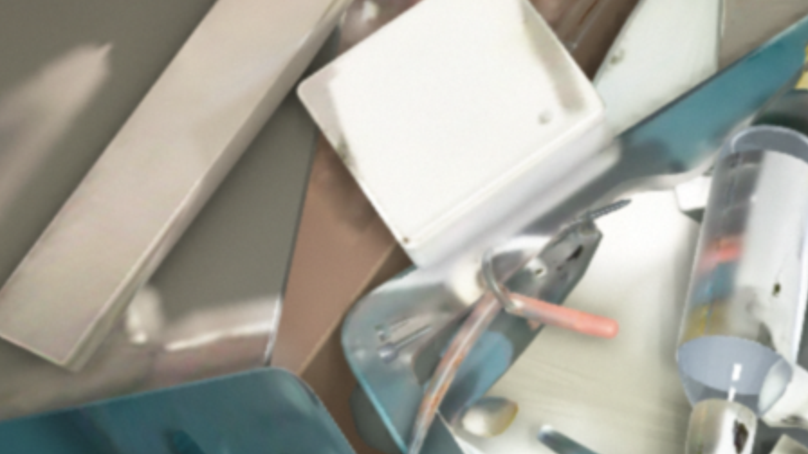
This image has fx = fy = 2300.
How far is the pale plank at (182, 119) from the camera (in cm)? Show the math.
Real size ≈ 5.3 cm
Edges: (148, 93), (237, 160)
Size in the image = √((237 − 148)² + (160 − 93)²) = 111 px
Distance from the camera = focal length × real size ÷ size in the image = 2300 × 5.3 ÷ 111 = 109.8 cm
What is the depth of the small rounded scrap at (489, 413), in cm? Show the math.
Real size ≈ 2.0 cm
Edges: (479, 435), (499, 396)
Size in the image = √((499 − 479)² + (435 − 396)²) = 44 px
Distance from the camera = focal length × real size ÷ size in the image = 2300 × 2.0 ÷ 44 = 104.5 cm
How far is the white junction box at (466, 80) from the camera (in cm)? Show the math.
Real size ≈ 11.1 cm
Edges: (344, 164), (548, 24)
Size in the image = √((548 − 344)² + (164 − 24)²) = 247 px
Distance from the camera = focal length × real size ÷ size in the image = 2300 × 11.1 ÷ 247 = 103.4 cm
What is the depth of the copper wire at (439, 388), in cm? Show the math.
Real size ≈ 7.9 cm
Edges: (407, 445), (494, 294)
Size in the image = √((494 − 407)² + (445 − 294)²) = 174 px
Distance from the camera = focal length × real size ÷ size in the image = 2300 × 7.9 ÷ 174 = 104.4 cm
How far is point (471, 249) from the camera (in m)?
1.055
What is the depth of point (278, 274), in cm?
109.5
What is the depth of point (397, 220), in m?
1.018
